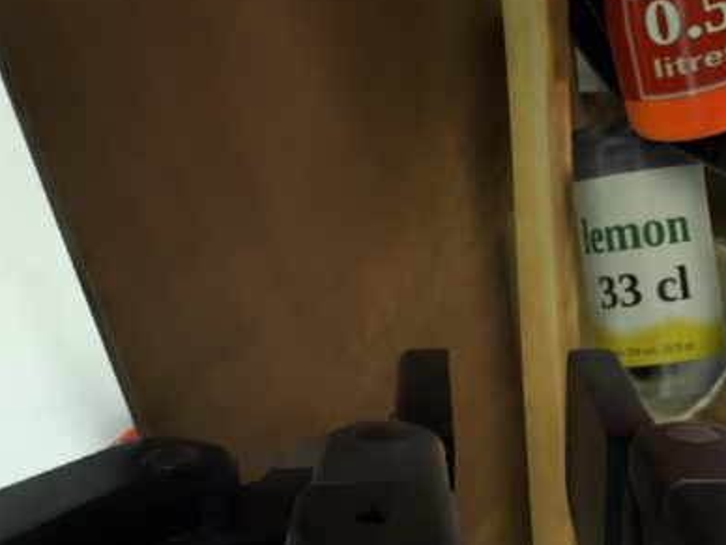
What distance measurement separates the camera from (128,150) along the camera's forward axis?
0.137 metres

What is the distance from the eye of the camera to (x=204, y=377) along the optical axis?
14.6 cm

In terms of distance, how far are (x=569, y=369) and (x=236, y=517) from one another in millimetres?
59

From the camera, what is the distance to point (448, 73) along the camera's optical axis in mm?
207

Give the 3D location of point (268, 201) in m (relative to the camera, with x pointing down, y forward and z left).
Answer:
(-0.010, 0.160, 0.013)

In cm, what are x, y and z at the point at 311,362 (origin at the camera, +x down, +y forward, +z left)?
(1.3, 16.6, 0.7)

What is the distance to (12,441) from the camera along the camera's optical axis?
17.99 inches

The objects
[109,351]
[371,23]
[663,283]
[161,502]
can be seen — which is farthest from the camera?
[663,283]

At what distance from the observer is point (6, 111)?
369mm

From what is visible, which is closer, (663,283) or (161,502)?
(161,502)

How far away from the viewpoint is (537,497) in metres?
0.207

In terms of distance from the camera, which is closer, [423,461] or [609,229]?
[423,461]

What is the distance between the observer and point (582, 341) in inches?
9.85

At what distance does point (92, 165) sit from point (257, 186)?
0.100 feet

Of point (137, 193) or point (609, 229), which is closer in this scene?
point (137, 193)

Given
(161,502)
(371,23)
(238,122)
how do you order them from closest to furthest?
(161,502), (238,122), (371,23)

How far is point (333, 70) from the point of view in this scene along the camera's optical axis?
0.576 ft

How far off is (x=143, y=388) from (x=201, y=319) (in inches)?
0.53

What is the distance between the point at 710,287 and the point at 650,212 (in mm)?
21

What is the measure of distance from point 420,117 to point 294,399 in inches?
2.36

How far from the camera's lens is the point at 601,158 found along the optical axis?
0.767 ft

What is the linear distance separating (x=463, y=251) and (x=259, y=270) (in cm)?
5.9

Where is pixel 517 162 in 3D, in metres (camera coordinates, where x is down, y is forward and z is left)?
(-0.020, 0.205, -0.028)
